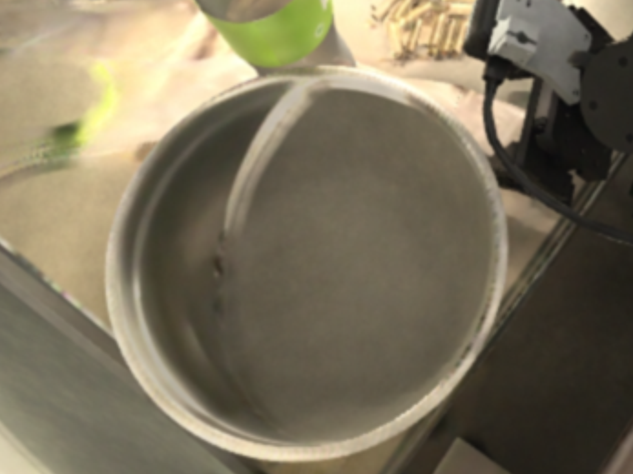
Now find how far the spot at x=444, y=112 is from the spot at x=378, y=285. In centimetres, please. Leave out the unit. 15.7
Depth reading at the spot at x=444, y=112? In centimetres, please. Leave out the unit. 44.3
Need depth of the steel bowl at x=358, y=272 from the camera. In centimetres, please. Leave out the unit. 54.9
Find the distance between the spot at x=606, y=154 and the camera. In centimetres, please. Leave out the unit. 46.1
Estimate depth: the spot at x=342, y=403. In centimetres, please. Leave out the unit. 51.3
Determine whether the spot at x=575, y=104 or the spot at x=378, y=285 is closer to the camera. spot at x=575, y=104
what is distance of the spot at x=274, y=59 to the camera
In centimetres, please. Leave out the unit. 48.1
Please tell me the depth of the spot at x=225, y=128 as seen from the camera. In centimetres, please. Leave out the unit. 51.1
